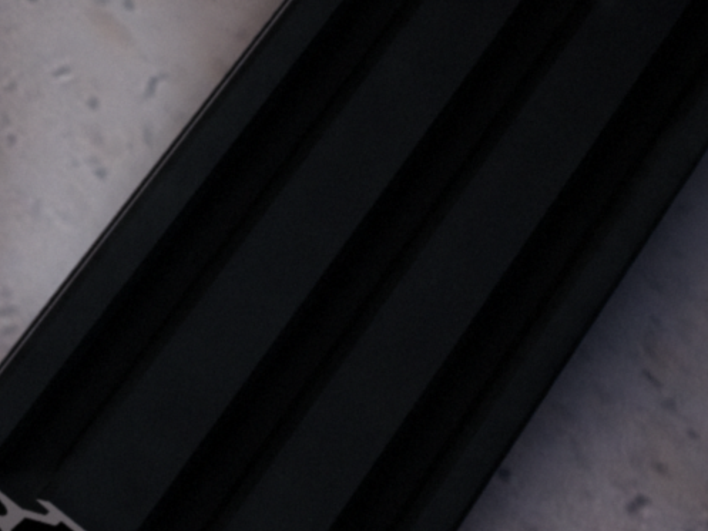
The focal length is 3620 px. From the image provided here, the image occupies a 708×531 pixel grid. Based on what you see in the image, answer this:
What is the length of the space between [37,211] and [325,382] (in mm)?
47

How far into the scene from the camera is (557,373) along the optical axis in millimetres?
489

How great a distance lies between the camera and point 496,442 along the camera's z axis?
48.1cm

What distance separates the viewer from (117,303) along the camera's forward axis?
1.527 feet

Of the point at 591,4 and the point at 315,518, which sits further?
the point at 591,4

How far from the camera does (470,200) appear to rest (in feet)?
1.619

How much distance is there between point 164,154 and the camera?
493mm

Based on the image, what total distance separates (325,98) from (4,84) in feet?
0.144

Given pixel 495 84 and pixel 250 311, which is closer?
pixel 250 311

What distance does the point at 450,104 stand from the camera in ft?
1.637

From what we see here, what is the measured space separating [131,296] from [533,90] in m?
0.069

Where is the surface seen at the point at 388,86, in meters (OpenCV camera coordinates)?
(0.005, -0.025, 0.495)

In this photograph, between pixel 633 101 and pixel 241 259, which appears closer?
pixel 241 259

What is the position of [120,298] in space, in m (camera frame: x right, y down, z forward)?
(-0.030, 0.004, 0.466)

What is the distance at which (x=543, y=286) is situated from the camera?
1.642ft

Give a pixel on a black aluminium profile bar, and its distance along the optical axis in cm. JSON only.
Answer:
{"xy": [205, 336], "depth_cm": 46.8}

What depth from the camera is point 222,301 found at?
1.545 ft
